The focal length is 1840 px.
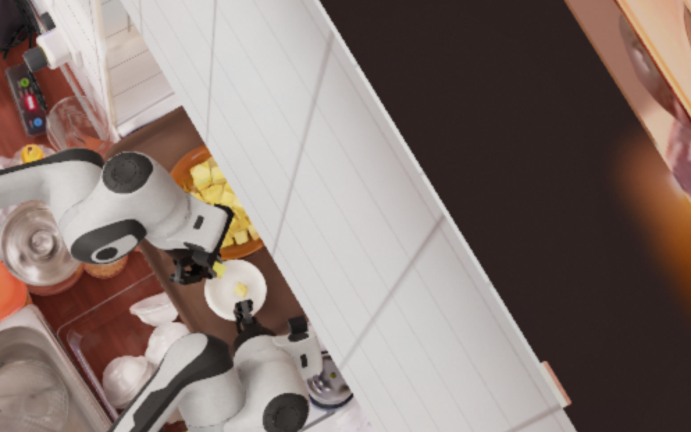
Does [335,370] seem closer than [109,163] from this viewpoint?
No

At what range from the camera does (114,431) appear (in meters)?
2.49

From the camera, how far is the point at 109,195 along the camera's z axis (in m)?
2.55

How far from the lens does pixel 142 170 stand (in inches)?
100.37

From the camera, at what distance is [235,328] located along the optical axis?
9.583 feet

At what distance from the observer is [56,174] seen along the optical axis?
2.62m

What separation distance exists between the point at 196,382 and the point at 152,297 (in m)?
0.56

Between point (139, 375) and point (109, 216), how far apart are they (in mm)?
492

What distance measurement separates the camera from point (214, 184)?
2939mm

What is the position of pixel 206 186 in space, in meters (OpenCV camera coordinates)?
(-0.223, -0.047, 2.940)

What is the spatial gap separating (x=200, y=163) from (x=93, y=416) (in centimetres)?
44.0

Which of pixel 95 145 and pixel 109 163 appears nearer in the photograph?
pixel 109 163

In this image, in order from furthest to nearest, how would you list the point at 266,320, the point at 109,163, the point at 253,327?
1. the point at 266,320
2. the point at 253,327
3. the point at 109,163

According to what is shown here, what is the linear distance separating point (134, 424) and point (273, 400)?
199 millimetres

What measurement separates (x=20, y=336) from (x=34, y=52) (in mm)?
466

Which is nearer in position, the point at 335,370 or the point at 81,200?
the point at 81,200

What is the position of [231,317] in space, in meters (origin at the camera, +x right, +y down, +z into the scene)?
(-0.178, 0.158, 2.865)

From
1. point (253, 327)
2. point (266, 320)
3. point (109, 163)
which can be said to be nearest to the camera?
point (109, 163)

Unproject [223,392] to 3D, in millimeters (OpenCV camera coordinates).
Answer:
(-171, 247, 2567)

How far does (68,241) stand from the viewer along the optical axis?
2.59 meters

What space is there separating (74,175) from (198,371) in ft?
1.11

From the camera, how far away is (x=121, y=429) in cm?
248.8

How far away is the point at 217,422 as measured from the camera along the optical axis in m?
2.58
